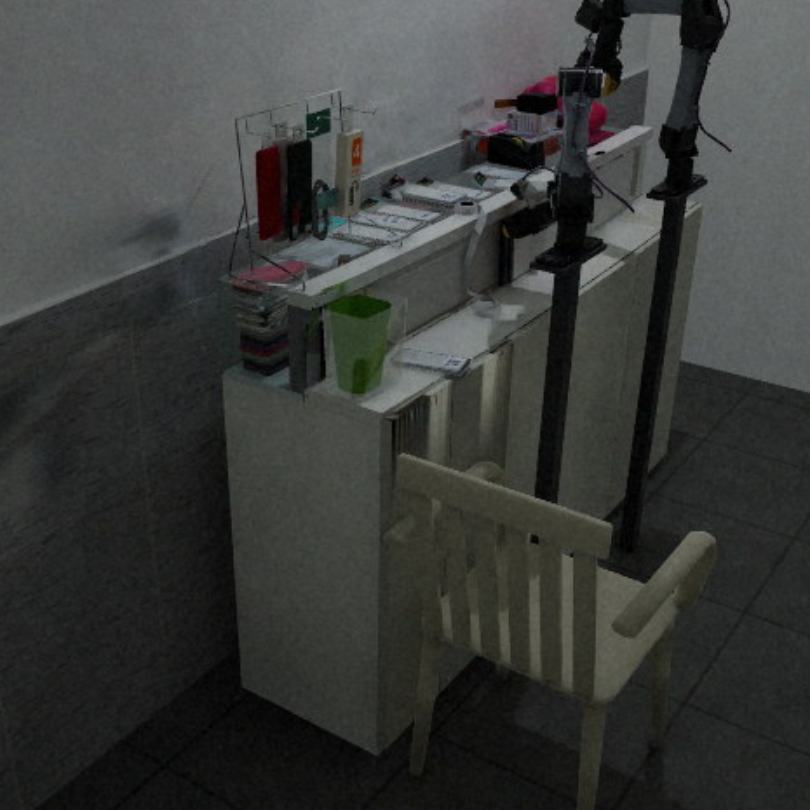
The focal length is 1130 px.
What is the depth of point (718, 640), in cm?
300.6
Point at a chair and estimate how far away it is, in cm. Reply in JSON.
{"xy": [509, 591], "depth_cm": 213.7}
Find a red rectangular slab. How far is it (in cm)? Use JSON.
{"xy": [265, 175], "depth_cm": 217.4}
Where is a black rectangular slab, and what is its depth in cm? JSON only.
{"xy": [302, 195], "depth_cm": 225.7}
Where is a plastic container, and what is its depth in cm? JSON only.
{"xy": [378, 344], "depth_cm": 221.5}
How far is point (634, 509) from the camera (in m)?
3.30
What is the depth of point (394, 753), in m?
2.64
